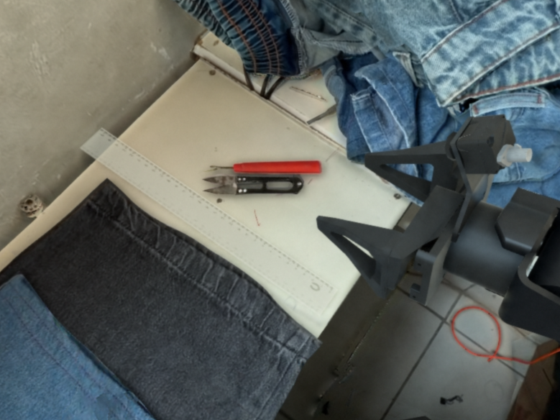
<question>How far into the scene is the black denim trousers, counting from the camera in inches?</question>
<answer>17.1</answer>
<question>What's the range from the camera to the clear plastic ruler in inches?</question>
<answer>18.6</answer>
<question>The clear plastic ruler at (300,290) is how far from the red seam ripper at (317,165) in inches?</question>
<answer>5.5</answer>
